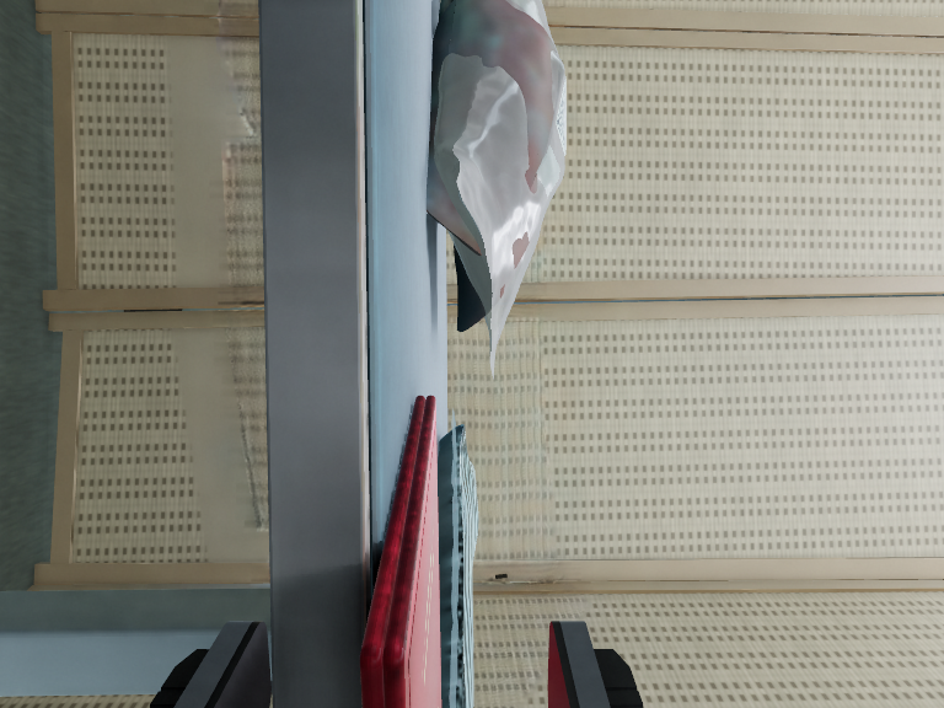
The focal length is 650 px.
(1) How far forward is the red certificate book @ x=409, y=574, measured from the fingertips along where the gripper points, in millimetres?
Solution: Roughly 20 mm
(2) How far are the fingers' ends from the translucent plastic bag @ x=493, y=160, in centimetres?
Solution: Roughly 33.2 cm
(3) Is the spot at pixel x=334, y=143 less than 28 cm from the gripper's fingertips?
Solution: Yes
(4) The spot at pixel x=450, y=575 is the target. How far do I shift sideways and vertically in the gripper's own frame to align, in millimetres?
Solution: 3 mm to the left; 174 mm down
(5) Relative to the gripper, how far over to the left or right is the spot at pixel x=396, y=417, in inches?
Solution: 0.4 in to the left
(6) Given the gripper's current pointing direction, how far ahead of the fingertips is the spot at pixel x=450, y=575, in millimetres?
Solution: Roughly 317 mm
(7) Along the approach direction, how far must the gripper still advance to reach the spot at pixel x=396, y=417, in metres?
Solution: Roughly 0.078 m
